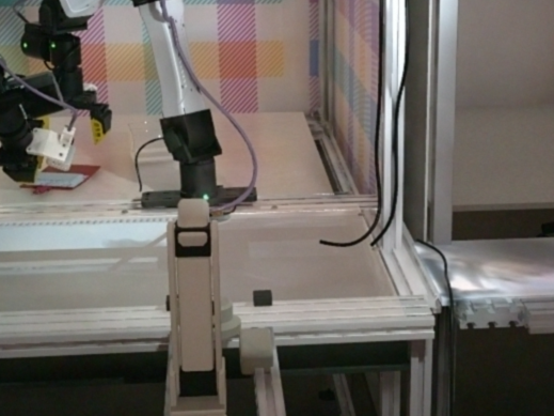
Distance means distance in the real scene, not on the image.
Q1. Tell me how far it is between the point at (470, 22) and the point at (305, 358). Reply in plain English.
A1. Around 1.41 metres, point to point.

Q2. I want to know how far the point at (528, 118) is from the camera. Reply in plain English.
A2. Approximately 2.72 metres.

Q3. What's the z-distance of the point at (268, 86) from the camera? Reply in plain English.
A3. 2.82 metres or so.

